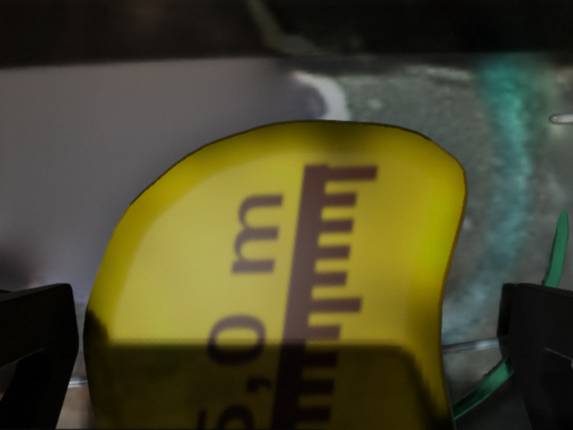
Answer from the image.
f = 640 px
(1) Is point <142, 398> nearer to the camera than point <533, 194>, or the other way round?
Solution: point <142, 398>
(2) Camera distance of the thin metal rod near <445, 351>?
Solution: about 5.8 inches
(3) Measure how far point <525, 45> and point <438, 39> are from each other.
Solution: about 0.8 inches
(4) In this picture, how far from the camera is the green wire near <504, 368>?
Solution: about 5.6 inches
